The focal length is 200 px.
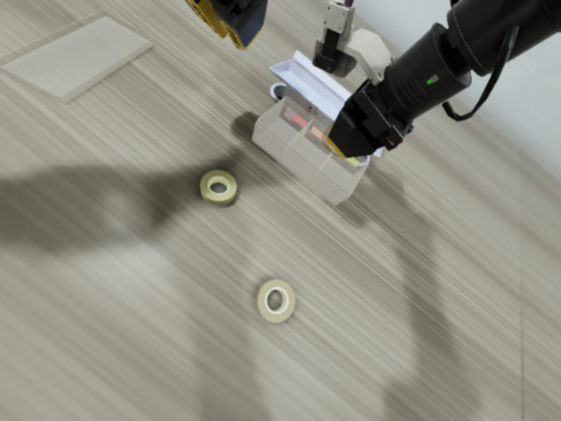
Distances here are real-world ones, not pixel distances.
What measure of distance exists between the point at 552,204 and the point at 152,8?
1275 millimetres

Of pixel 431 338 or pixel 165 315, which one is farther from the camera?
pixel 431 338

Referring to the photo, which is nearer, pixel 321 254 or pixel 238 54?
pixel 321 254

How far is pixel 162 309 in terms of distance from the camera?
252mm

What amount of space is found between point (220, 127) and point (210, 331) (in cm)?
33.4

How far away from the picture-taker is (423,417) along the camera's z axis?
0.299 m

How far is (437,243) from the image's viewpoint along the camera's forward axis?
0.440 metres

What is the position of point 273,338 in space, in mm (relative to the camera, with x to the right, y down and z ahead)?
(-9, 176, 277)

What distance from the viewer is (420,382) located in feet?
1.038

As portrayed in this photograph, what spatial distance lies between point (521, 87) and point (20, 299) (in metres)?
1.281

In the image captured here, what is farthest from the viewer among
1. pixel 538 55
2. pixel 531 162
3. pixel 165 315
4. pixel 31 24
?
pixel 531 162

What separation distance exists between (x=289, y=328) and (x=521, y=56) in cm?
104.2

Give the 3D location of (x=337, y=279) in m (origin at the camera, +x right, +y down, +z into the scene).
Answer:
(0.095, 0.115, 0.338)

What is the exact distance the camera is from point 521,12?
0.390ft

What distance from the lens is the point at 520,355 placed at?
0.396m

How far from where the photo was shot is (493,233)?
513 millimetres

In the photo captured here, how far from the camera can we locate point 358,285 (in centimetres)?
34.5
